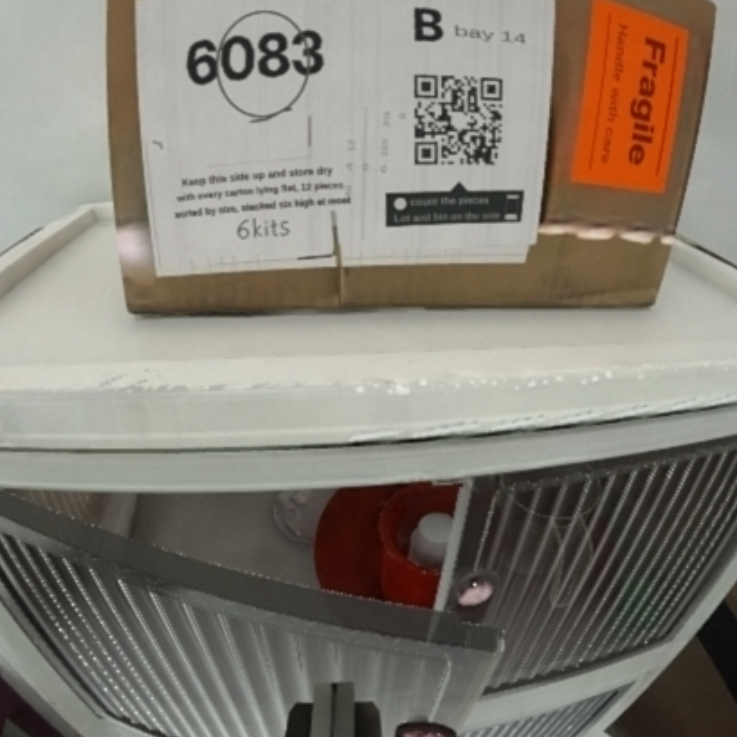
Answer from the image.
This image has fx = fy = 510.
**Do you think the cardboard box at pixel 577,78 or pixel 76,456 is closer to the camera?**
Between the cardboard box at pixel 577,78 and pixel 76,456, the one that comes first in depth is pixel 76,456.

**Give me the range from the camera to pixel 510,247. A rough figure will do.**
Pixel 510,247 is at a depth of 20 centimeters.

**Find the distance between pixel 163,312 and the camera. A rough figure will do.**
The range from the camera to pixel 163,312 is 20 centimeters.

**How far away does pixel 447,94 sit from the point where this was shot? A rough figure will do.**
As far as I can tell, pixel 447,94 is 17 centimeters from the camera.

**Check whether pixel 523,224 lies at a greater depth than pixel 665,703.**
nope

**Guess how far pixel 305,316 is from the lens. A rough figure will do.**
Seen from the camera, pixel 305,316 lies at a depth of 21 centimeters.

